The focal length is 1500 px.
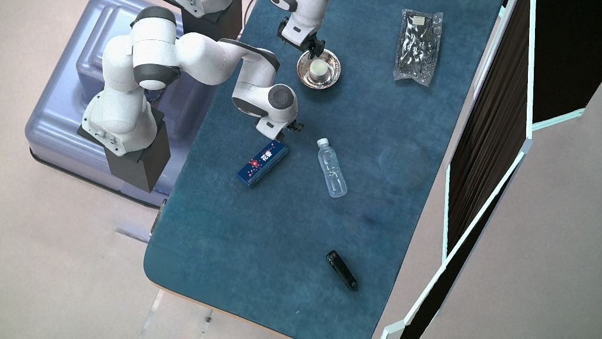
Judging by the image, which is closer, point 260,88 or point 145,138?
point 260,88

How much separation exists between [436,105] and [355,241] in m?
0.496

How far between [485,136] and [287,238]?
64.9 centimetres

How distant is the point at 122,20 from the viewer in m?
4.555

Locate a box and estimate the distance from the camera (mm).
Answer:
[257, 172], 4411 mm

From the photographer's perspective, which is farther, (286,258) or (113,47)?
(286,258)

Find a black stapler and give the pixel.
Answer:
[337,262]

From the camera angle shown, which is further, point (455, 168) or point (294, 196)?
point (455, 168)

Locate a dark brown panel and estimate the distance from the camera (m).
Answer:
[517,78], 3.749 m

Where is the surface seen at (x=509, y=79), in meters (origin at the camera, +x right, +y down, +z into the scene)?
(0.539, -0.233, 3.880)

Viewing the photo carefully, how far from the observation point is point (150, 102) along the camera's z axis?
183.26 inches

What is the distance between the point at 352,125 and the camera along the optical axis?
4.506 m

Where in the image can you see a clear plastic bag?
(415, 47)

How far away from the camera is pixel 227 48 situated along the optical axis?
12.944 feet

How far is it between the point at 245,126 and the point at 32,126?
78.0 centimetres

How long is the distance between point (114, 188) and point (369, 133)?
971mm

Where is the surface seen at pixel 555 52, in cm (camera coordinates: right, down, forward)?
(76.7, -35.1, 451.5)

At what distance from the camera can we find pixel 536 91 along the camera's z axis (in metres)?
4.854

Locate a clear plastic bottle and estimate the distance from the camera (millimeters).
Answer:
(333, 178), 4400 millimeters

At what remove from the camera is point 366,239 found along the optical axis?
14.434 feet

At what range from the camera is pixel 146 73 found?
12.415 ft

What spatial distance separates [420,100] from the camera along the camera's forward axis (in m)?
4.537
